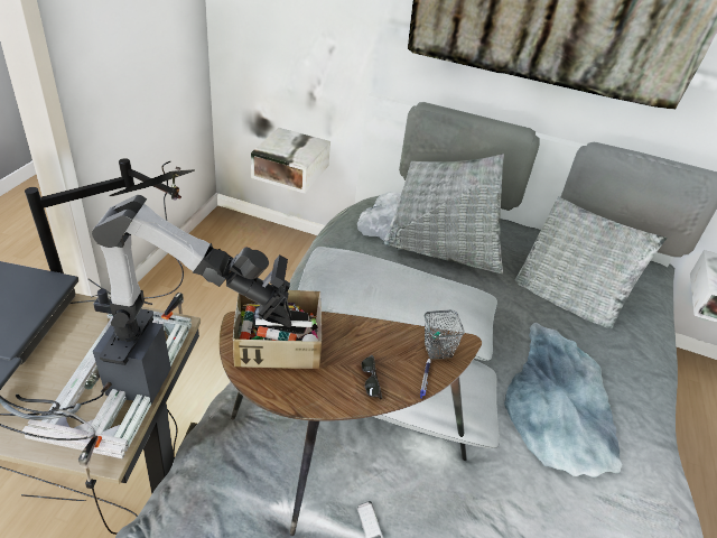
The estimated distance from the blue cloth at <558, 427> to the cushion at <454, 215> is 0.96 m.
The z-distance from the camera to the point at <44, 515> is 2.25 m.
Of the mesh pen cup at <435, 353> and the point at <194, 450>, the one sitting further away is the point at <194, 450>.
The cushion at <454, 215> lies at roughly 2.61 m from the camera.
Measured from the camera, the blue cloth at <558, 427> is 2.12 m away.
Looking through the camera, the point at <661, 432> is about 2.22 m away.
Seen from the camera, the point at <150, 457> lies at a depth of 1.98 m.
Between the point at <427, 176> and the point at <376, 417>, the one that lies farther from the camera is the point at <427, 176>.
